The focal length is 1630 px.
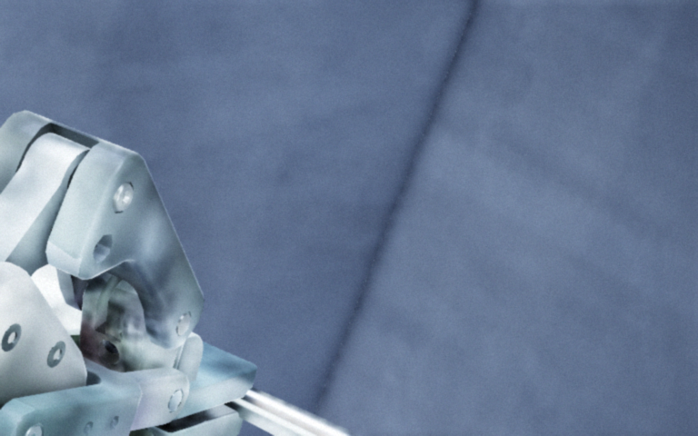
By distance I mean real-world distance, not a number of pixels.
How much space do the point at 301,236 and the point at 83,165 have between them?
27.0cm

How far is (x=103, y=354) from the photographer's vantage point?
1.111 feet

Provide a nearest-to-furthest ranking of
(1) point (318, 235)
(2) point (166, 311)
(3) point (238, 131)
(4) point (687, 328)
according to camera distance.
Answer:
(2) point (166, 311) < (4) point (687, 328) < (3) point (238, 131) < (1) point (318, 235)

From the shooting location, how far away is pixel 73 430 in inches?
11.72

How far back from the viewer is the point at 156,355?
338 millimetres

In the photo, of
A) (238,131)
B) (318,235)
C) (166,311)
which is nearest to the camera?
(166,311)

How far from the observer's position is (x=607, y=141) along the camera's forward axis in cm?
51.7

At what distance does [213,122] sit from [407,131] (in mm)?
84

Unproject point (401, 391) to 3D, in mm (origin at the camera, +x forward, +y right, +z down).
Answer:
(565, 18, 60)

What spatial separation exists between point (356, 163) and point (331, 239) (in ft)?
0.092

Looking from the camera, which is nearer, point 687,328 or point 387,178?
point 687,328

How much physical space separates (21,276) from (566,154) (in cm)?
28.1

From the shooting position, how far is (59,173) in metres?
0.290

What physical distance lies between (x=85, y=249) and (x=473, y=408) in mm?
274

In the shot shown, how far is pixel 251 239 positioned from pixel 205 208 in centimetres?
2.4

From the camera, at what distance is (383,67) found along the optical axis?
21.72 inches

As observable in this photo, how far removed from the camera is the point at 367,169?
0.565m

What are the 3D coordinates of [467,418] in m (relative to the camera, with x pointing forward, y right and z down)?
(0.542, 0.039, 0.066)

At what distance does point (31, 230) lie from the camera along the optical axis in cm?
28.6

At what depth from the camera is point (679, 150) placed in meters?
0.497

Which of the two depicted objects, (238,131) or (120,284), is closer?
(120,284)

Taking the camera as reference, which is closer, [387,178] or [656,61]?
[656,61]

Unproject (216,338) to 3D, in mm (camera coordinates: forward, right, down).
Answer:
(550, -45, 41)
